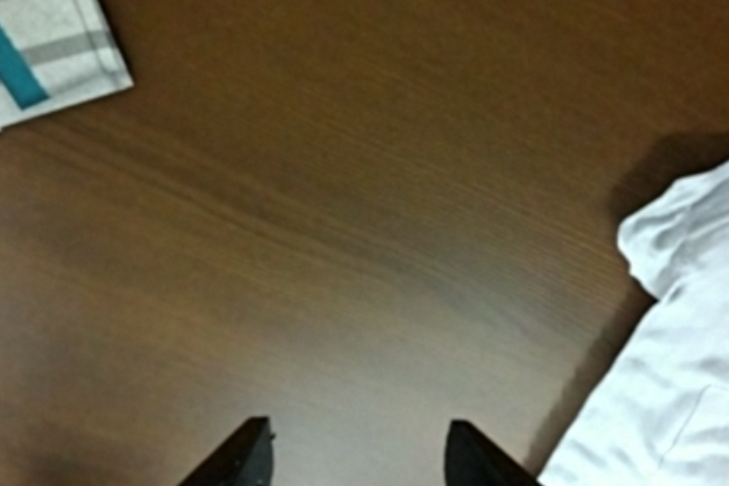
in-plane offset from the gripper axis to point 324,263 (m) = left 0.015, down 0.016
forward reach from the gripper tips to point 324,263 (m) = 0.157
